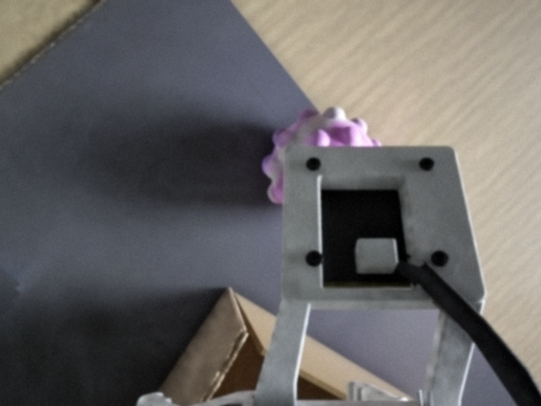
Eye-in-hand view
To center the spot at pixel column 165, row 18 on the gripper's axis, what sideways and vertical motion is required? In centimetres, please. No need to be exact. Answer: Move the gripper 8 centimetres left and 18 centimetres up.
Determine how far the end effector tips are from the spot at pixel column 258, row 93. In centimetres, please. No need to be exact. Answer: Distance is 17 centimetres.
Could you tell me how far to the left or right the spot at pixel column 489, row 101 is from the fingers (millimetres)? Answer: Probably 128 millimetres right.
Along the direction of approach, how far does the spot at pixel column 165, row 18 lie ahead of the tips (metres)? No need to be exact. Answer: Close to 0.05 metres.
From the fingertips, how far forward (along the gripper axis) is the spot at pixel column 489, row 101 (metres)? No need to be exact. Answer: It's 0.12 metres.
